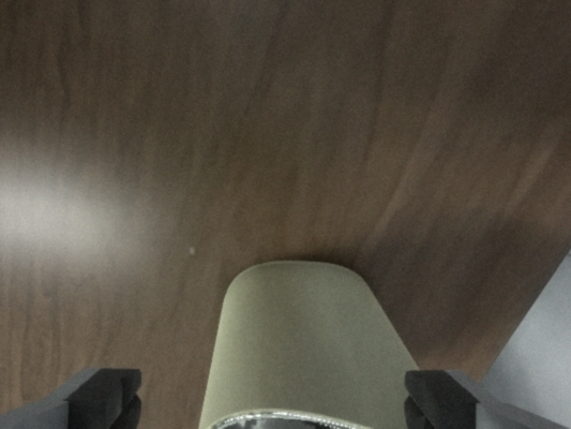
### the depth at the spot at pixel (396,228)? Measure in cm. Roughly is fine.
24 cm

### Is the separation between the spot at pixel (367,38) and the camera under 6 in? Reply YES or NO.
NO

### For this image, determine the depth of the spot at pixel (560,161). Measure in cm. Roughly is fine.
23 cm

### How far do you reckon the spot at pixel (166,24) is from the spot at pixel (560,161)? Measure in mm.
307 mm

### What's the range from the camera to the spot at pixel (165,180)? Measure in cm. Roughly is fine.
22 cm

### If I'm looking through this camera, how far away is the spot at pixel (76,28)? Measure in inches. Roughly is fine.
7 in

